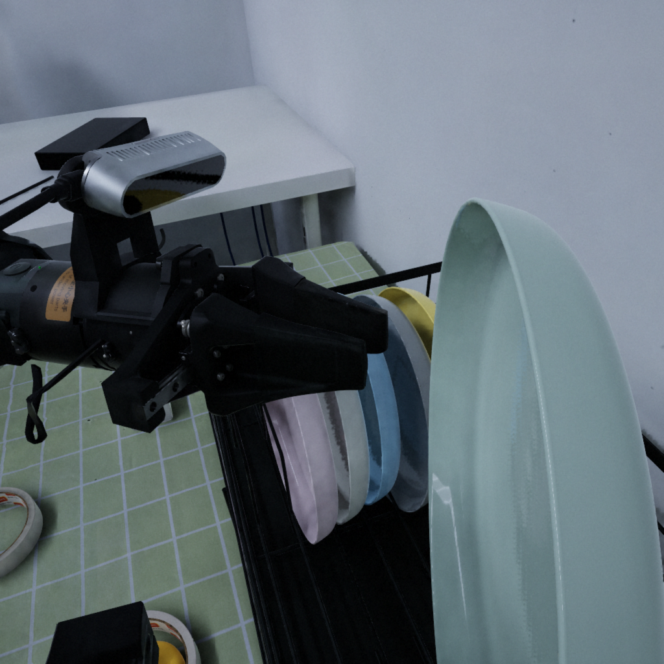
Looking at the white tape roll located at <6, 557> and the pale green plate located at <502, 372>, the camera sits closer to the pale green plate.
Of the black dish rack located at <259, 607> and the spot at <524, 461>, the one with the larger depth is the black dish rack located at <259, 607>.
Looking at the spot at <434, 658> and the spot at <74, 175>, what sits nearer the lens is the spot at <74, 175>.
The real-world distance between the black dish rack located at <259, 607> and the white tape roll located at <6, 557> is approximately 10.0 inches.
The spot at <566, 52> has a depth from the camera of 16.0 inches.
The distance from the camera to the spot at <143, 142> is 9.8 inches.
Judging by eye, the spot at <530, 23> is 17.1 inches from the camera.
